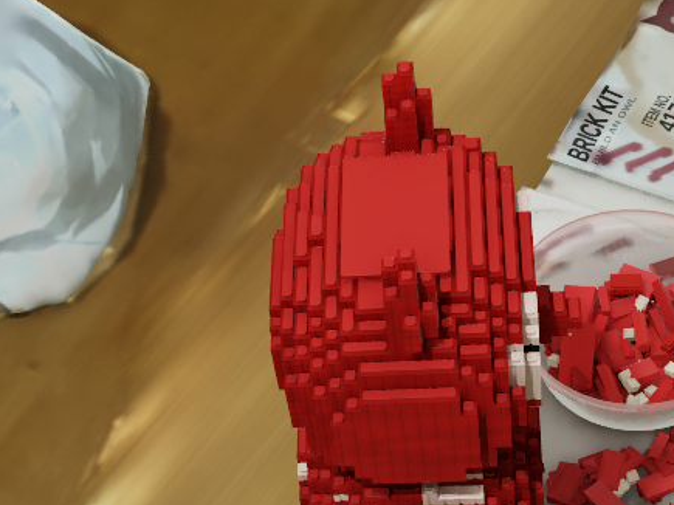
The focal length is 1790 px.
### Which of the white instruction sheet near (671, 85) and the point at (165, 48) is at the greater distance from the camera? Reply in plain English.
Of the white instruction sheet near (671, 85) and the point at (165, 48), the more distant from the viewpoint is the point at (165, 48).

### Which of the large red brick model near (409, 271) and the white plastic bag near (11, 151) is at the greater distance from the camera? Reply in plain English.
Of the large red brick model near (409, 271) and the white plastic bag near (11, 151), the more distant from the viewpoint is the white plastic bag.

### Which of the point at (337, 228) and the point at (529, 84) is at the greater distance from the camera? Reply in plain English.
Of the point at (337, 228) and the point at (529, 84), the more distant from the viewpoint is the point at (529, 84).

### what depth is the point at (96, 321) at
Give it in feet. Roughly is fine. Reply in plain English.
Judging by eye, the point at (96, 321) is 6 ft from the camera.

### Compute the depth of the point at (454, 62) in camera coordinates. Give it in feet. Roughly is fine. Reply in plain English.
The point at (454, 62) appears at a camera distance of 7 ft.

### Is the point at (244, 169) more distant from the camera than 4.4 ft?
yep

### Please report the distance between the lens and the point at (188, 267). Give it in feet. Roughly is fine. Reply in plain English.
The range from the camera to the point at (188, 267) is 6 ft.

